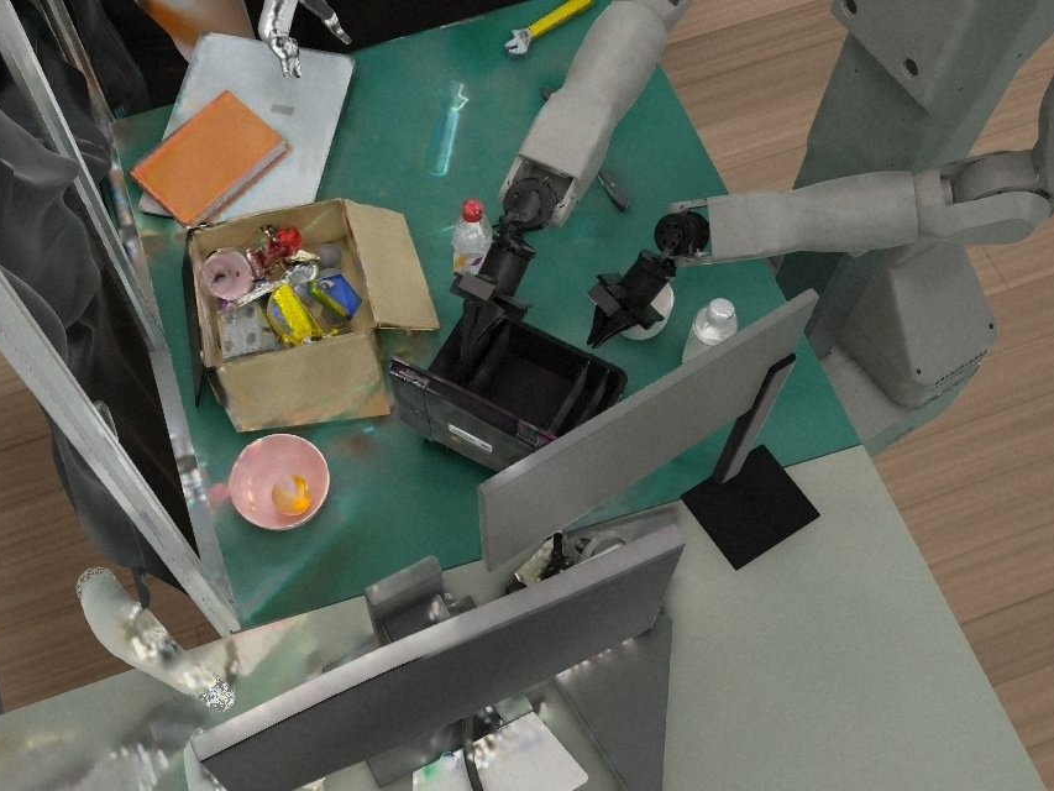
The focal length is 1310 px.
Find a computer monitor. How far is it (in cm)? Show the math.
Location: (430, 654)
Edges: (209, 772), (679, 530)
Size in pixels = sqrt((679 - 209)^2 + (772 - 530)^2) = 529 px
Physical size: about 60.3 cm
Depth = focal length * physical size / size in pixels = 1310 * 60.3 / 529 = 149.3 cm
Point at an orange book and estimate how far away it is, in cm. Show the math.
Location: (240, 145)
Edges: (155, 201), (259, 117)
Size in pixels = sqrt((259 - 155)^2 + (201 - 117)^2) = 134 px
Physical size: about 23.3 cm
Depth = focal length * physical size / size in pixels = 1310 * 23.3 / 134 = 227.8 cm
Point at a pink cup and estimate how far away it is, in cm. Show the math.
Location: (230, 286)
Edges: (199, 273), (251, 273)
Size in pixels = 251 - 199 = 52 px
Physical size: about 8.3 cm
Depth = focal length * physical size / size in pixels = 1310 * 8.3 / 52 = 209.1 cm
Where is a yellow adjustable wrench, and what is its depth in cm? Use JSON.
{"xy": [527, 37], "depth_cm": 234.2}
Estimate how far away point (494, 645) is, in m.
1.54
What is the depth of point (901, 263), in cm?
244.1
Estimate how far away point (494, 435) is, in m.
1.74
